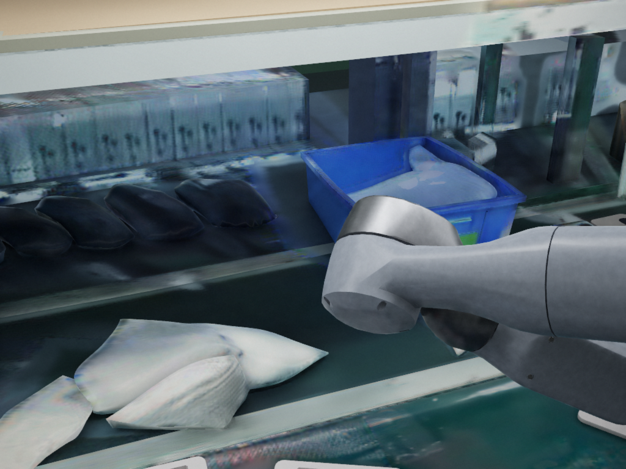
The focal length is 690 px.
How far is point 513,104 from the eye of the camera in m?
1.963

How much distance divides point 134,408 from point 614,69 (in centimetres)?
174.6

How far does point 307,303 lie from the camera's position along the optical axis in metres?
1.210

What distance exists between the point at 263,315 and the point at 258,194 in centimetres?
44.6

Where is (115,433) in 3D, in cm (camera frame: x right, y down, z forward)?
(-26.6, 26.8, 93.3)

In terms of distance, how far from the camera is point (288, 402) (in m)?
0.980

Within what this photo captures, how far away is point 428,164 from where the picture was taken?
154.8cm

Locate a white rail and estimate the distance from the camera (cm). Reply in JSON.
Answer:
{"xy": [165, 452], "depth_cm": 89.1}

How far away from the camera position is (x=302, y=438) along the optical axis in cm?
91.8

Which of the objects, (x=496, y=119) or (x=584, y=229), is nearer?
(x=584, y=229)

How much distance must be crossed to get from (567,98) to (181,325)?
1037mm

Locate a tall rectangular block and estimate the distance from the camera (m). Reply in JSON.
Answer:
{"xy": [585, 60], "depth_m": 1.527}

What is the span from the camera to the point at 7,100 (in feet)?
5.755

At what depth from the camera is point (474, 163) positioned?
1416 millimetres

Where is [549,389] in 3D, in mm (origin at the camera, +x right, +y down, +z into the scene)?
(218, 143, 636)

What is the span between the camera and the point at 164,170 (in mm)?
1727

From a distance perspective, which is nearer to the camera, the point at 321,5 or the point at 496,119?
the point at 321,5

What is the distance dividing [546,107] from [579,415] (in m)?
1.277
